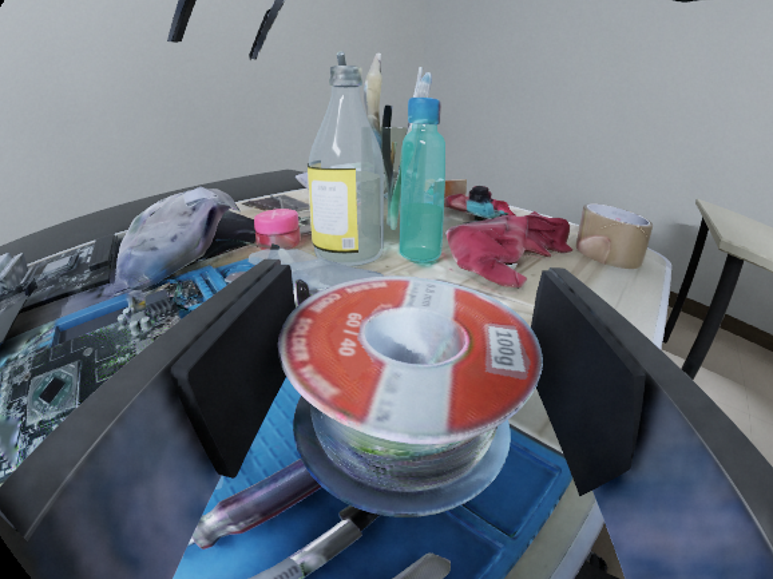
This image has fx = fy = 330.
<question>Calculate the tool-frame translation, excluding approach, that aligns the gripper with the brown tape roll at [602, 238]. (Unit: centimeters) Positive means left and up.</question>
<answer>-20.1, -4.3</answer>
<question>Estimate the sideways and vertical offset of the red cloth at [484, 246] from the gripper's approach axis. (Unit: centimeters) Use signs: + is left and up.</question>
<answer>-6.0, -4.5</answer>
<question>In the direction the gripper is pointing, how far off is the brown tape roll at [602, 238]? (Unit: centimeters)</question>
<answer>24.8</answer>
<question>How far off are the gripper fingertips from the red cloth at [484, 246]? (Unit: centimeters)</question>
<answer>22.1</answer>
